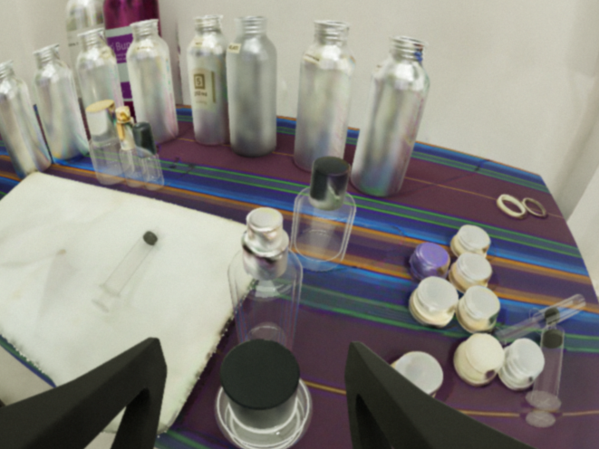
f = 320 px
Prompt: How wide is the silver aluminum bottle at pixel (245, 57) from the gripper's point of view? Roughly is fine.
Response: It's about 2 inches across.

